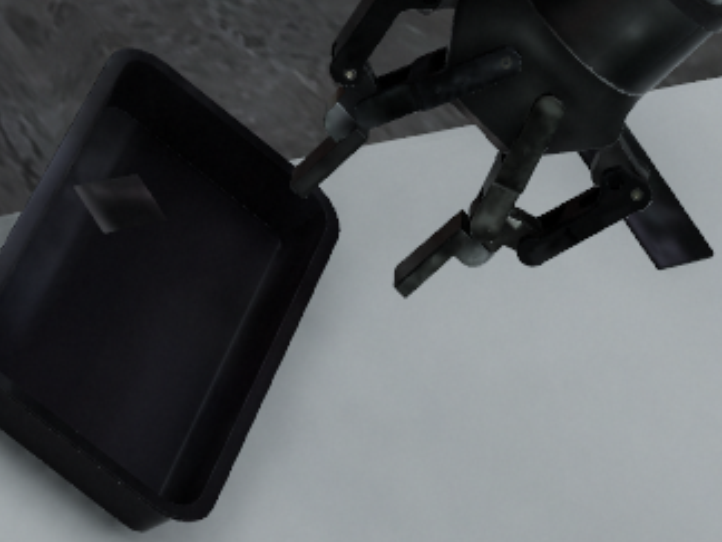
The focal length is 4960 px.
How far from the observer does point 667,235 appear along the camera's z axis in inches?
88.29

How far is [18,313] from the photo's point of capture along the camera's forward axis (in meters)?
1.92

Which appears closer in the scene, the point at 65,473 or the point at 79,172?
the point at 65,473

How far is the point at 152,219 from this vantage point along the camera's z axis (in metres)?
2.01

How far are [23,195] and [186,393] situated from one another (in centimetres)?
135.5

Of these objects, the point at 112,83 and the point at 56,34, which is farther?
the point at 56,34

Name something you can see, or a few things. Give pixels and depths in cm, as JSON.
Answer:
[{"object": "black tray", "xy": [208, 302], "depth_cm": 200.2}]

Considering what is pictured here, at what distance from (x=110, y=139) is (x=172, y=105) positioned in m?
0.03

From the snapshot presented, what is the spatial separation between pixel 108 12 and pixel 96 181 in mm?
1489

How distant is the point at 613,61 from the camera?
1.90 meters

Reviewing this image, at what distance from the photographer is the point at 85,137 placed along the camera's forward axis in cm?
198.7

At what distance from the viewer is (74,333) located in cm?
193.6

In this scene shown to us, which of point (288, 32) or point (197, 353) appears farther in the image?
point (288, 32)

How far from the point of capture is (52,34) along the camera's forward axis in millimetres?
3428

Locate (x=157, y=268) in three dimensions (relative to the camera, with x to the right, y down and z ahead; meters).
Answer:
(-0.082, -0.001, 1.994)

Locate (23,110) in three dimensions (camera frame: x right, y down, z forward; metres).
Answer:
(-0.228, -0.108, 3.355)

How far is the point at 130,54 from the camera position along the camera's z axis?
202.7cm

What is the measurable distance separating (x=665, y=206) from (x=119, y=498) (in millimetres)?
460
